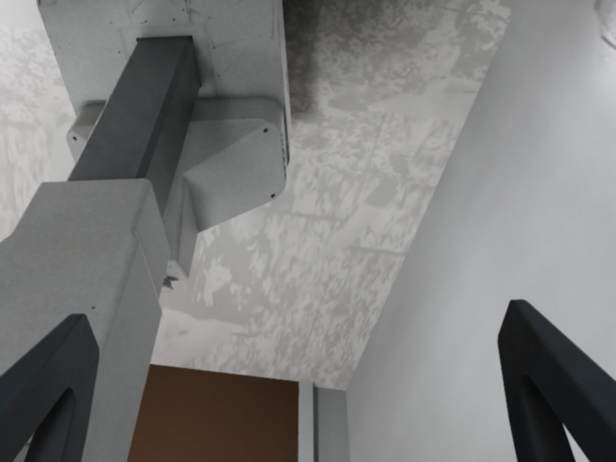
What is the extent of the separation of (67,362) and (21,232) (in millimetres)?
734

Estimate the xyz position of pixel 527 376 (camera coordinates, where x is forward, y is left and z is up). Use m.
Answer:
(0.115, -0.043, -0.029)

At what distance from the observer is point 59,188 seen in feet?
2.751

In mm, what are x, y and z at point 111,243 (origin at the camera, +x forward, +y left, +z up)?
(744, 249, -16)

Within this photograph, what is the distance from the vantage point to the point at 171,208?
1.187m

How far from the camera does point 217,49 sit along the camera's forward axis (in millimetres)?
1283

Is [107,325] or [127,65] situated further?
[127,65]

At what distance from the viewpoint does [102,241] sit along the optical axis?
748 millimetres

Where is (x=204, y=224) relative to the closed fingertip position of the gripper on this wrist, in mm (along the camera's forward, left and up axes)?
(1202, 232, 34)

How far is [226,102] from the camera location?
134.3 cm

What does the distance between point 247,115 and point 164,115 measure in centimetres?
29.5

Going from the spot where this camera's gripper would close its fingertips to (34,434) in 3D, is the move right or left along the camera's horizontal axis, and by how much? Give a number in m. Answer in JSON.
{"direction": "left", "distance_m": 0.051}

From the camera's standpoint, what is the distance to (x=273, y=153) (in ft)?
4.352

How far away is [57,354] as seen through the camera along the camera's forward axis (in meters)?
0.109

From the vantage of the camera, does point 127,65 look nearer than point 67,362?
No

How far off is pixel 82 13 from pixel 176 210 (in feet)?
1.531

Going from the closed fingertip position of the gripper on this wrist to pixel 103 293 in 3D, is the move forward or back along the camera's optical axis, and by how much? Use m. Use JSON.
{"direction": "forward", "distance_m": 0.552}

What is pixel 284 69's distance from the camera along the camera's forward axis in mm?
1386

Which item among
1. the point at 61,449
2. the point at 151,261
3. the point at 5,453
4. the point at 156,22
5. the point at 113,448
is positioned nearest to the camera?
the point at 5,453

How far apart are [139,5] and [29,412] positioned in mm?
1263

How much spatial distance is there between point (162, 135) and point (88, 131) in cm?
37.3

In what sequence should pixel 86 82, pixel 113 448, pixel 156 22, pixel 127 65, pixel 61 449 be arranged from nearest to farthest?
1. pixel 61 449
2. pixel 113 448
3. pixel 127 65
4. pixel 156 22
5. pixel 86 82

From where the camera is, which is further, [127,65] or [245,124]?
[245,124]

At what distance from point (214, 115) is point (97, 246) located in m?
0.625

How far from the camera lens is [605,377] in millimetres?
95

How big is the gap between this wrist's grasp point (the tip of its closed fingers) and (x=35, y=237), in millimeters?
723

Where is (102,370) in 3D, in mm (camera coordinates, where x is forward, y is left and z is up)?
(618, 217, -148)
